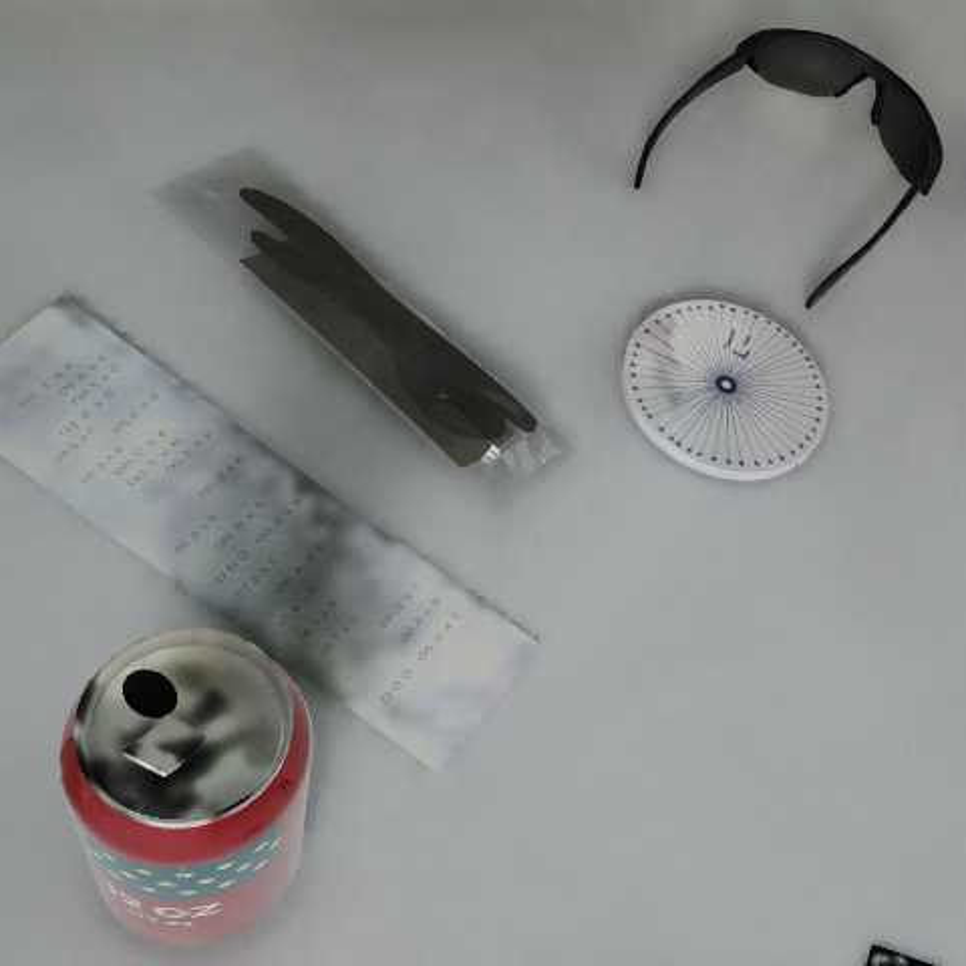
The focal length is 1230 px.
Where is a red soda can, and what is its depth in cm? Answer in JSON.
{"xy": [204, 830], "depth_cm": 31.8}
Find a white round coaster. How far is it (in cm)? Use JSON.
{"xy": [691, 375], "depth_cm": 58.7}
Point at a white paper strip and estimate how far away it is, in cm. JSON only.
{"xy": [93, 383], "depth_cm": 50.8}
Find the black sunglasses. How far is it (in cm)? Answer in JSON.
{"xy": [906, 123], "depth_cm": 71.5}
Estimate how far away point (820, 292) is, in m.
0.630
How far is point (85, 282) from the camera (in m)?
0.536
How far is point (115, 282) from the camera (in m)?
0.540
